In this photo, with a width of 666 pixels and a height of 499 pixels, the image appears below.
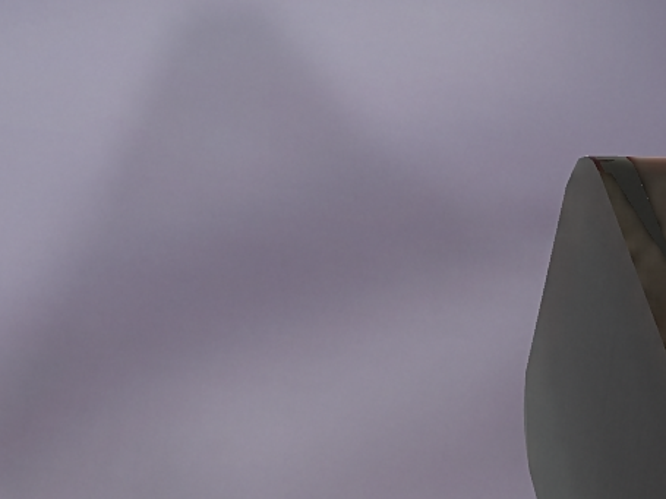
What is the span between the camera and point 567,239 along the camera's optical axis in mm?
91

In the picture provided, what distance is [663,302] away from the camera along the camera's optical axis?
79mm

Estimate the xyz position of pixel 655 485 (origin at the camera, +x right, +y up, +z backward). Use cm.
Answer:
(1.4, -1.1, -7.8)

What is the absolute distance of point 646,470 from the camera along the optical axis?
0.079 m

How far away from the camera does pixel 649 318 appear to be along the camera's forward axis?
78 millimetres

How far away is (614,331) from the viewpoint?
0.083 meters

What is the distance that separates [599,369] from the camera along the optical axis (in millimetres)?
86

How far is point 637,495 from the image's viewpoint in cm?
8.0

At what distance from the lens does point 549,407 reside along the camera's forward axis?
95mm

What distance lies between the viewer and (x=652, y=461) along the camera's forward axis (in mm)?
78
